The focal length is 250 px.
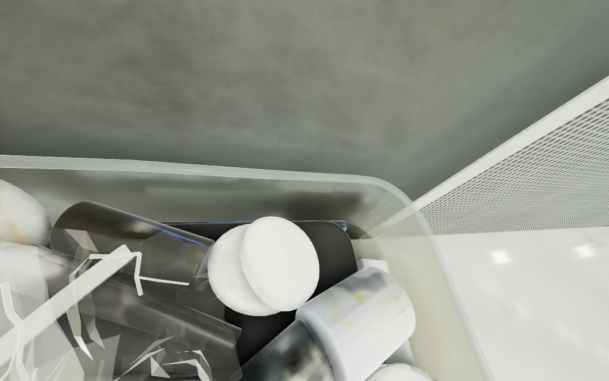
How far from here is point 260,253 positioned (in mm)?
91

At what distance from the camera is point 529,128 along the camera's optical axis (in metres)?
0.10

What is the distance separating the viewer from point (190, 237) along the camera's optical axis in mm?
102

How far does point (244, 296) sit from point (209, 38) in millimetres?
88

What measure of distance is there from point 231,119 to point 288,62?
0.03 m

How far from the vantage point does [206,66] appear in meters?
0.08

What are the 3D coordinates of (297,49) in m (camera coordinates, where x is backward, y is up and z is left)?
(-0.077, 0.043, 0.002)

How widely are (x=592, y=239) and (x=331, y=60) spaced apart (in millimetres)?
309

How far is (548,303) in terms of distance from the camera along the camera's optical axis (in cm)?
17.5

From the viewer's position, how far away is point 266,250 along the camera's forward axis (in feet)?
0.30

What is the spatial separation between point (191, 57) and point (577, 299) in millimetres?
286

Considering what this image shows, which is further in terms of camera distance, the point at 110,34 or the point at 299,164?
the point at 299,164

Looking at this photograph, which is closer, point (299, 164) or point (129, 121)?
point (129, 121)

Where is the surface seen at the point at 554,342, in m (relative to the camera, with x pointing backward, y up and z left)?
(-0.160, -0.097, -0.160)

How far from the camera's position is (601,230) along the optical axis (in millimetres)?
243

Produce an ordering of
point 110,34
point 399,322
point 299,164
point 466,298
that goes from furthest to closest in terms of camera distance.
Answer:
point 466,298 → point 299,164 → point 399,322 → point 110,34

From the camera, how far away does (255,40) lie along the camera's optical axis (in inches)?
2.87
